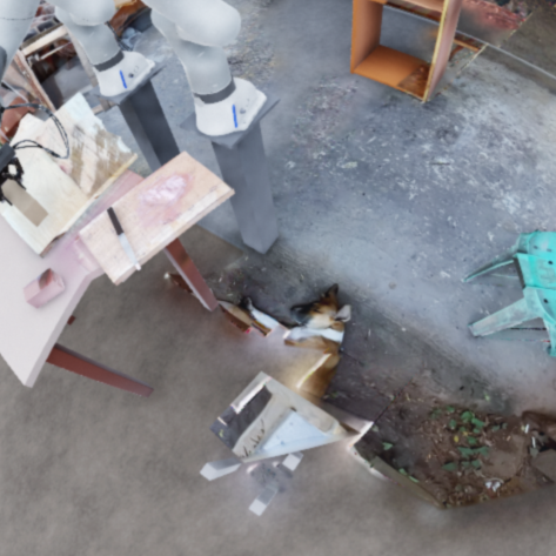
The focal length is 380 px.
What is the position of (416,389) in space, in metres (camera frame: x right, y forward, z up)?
(0.573, 1.446, -0.459)

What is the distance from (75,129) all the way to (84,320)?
3.272ft

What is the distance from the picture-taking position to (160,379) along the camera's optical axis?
61.09 inches

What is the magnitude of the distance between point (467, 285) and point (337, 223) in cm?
65.7

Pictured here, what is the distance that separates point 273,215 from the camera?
1.552 meters

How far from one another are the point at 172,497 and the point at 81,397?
24.56 inches

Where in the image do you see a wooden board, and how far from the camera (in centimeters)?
[141, 230], 85.3 centimeters

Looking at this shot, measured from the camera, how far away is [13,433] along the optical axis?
1473 millimetres

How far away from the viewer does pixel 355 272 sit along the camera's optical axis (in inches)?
63.63

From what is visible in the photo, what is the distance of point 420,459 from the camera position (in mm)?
1328

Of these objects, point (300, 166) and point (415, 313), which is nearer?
point (415, 313)

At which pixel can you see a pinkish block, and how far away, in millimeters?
[34,288], 779 millimeters

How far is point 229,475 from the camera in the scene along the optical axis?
4.479 feet

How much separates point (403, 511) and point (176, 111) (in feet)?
8.080

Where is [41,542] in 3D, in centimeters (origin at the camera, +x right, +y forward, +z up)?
(-111.2, 123.9, -126.2)

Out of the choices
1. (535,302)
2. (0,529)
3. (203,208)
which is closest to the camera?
(203,208)

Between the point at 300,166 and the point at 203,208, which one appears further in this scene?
the point at 300,166

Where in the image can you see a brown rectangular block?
(31, 212)

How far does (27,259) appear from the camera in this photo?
0.879 metres

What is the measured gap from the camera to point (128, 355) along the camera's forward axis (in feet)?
5.273
